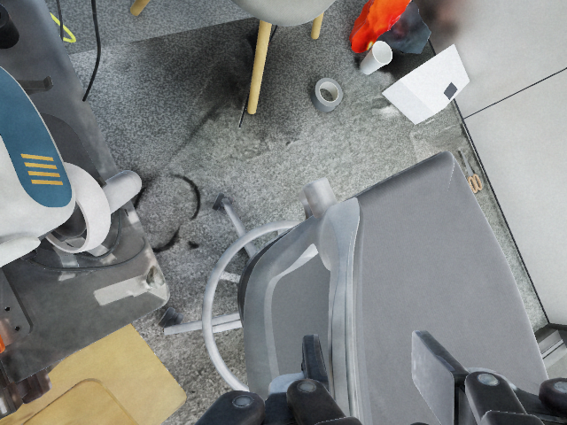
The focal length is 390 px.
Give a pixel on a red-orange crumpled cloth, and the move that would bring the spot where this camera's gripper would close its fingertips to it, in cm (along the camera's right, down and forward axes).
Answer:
[362, 35], offset (27.5, -74.5, 136.0)

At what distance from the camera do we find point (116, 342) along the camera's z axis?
1141 millimetres

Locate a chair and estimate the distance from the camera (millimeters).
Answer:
(280,14), 954 millimeters

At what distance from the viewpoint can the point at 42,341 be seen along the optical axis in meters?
0.467

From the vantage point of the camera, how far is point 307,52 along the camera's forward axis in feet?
4.961

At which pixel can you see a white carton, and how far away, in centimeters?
(433, 96), 152.3 centimeters

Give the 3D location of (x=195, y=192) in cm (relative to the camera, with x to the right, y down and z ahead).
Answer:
(-29.2, -6.6, 129.6)

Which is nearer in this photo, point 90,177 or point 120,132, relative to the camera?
point 90,177

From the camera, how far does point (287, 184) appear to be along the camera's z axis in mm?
1406

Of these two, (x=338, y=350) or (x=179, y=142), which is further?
(x=179, y=142)

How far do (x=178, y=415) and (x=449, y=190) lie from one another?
1.021 metres

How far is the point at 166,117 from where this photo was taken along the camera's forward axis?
1.300 meters

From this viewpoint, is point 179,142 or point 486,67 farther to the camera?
point 486,67

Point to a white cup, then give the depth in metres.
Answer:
(382, 50), 1.514 metres

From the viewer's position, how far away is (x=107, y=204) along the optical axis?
38.9 centimetres

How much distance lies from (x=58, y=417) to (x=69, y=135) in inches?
14.66

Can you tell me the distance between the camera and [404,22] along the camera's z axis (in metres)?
1.595

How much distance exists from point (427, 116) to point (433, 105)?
4.8 cm

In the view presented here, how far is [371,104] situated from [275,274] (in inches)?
51.81

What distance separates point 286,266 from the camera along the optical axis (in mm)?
403

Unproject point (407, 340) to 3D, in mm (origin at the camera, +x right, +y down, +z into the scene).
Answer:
(197, 204, 625)
